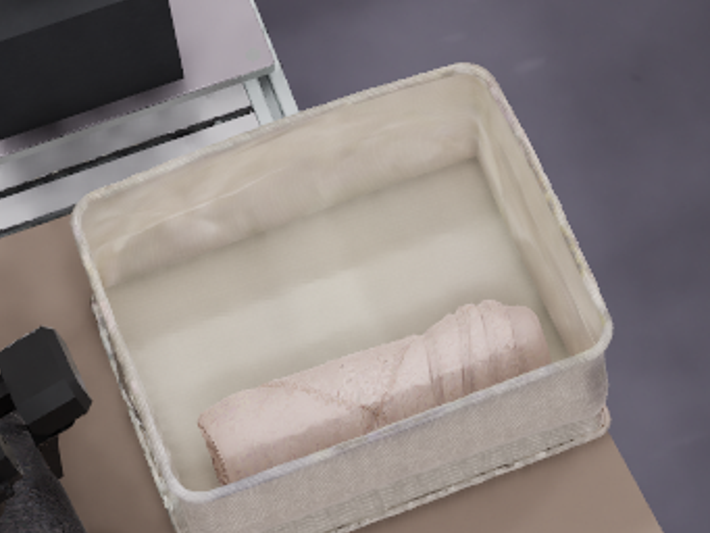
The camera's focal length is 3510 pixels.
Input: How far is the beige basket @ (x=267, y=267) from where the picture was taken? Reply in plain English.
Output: The beige basket @ (x=267, y=267) appears at a camera distance of 2.28 metres.
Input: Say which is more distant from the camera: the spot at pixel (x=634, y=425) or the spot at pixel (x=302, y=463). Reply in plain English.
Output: Looking at the spot at pixel (x=634, y=425) and the spot at pixel (x=302, y=463), the one further back is the spot at pixel (x=634, y=425).
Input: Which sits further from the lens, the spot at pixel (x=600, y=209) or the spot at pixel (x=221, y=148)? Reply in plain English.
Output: Comparing the spot at pixel (x=221, y=148) with the spot at pixel (x=600, y=209), the object at greater depth is the spot at pixel (x=600, y=209).
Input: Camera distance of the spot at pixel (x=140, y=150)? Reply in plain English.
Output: The spot at pixel (x=140, y=150) is at a depth of 2.51 metres.
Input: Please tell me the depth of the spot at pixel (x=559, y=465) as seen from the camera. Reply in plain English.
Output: The spot at pixel (x=559, y=465) sits 2.23 metres from the camera.
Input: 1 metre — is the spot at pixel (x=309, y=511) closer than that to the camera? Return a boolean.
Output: False
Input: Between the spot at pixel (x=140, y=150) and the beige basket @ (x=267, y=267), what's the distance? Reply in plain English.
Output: Straight-line distance, the spot at pixel (x=140, y=150) to the beige basket @ (x=267, y=267): 0.27 metres.
